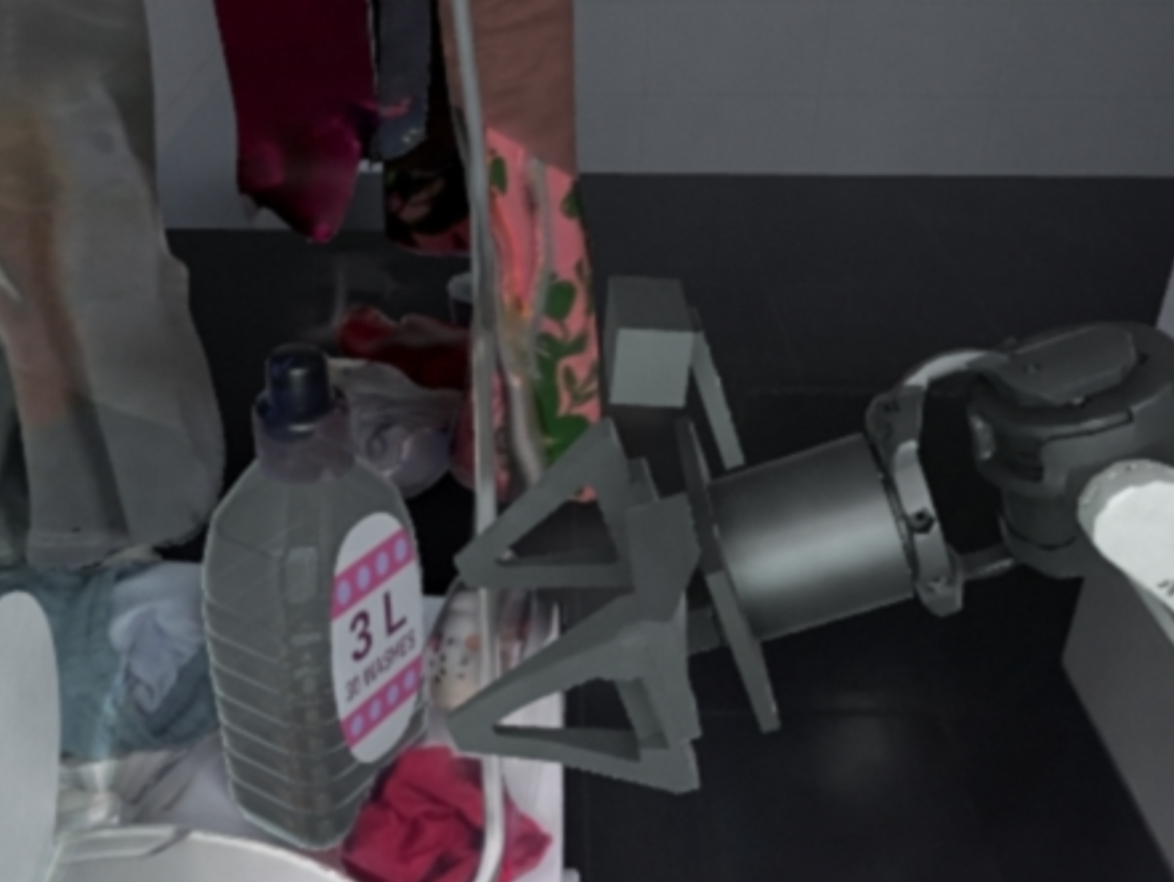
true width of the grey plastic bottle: 138 mm
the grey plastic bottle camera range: 790 mm
